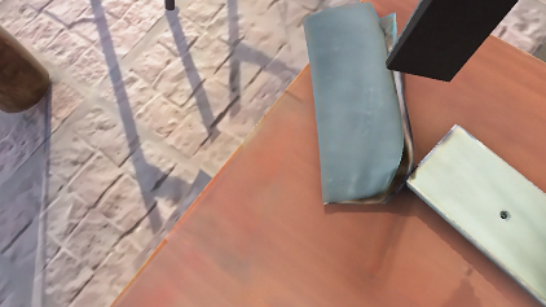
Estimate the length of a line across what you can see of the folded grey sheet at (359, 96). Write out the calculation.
Physical span ≈ 13.0 cm
Endpoints: (349, 3), (371, 204)
Span in the image = √((371 - 349)² + (204 - 3)²) = 202 px
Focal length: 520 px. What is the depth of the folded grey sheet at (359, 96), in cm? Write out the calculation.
Depth = focal length × physical span / span in the image = 520 × 13.0 / 202 = 33.5 cm
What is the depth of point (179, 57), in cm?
125.2
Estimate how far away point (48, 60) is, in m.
1.273
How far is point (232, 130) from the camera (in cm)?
117.1
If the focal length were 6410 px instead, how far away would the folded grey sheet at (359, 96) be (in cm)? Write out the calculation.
Depth = focal length × physical span / span in the image = 6410 × 13.0 / 202 = 412.5 cm
